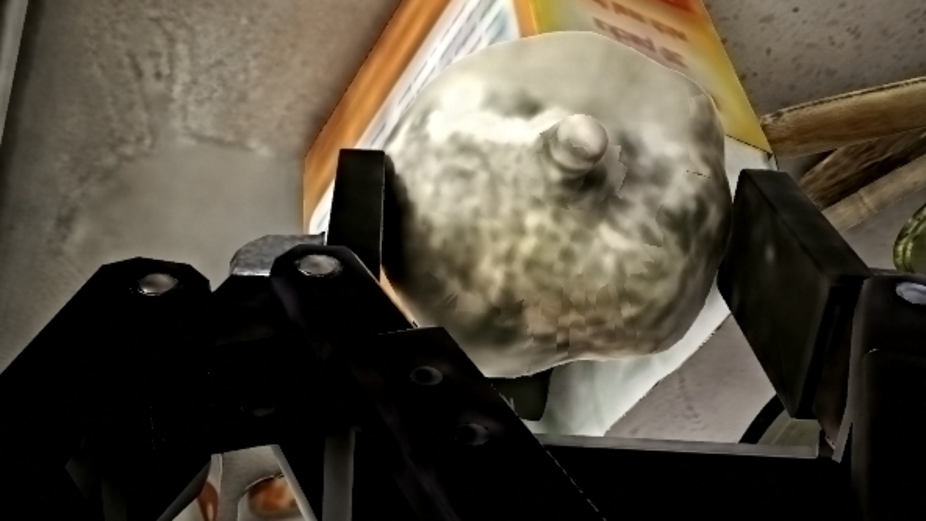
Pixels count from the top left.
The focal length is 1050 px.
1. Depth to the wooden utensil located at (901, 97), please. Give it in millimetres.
approximately 346 millimetres
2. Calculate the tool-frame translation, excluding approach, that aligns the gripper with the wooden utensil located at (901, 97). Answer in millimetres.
143 millimetres right, 41 millimetres down
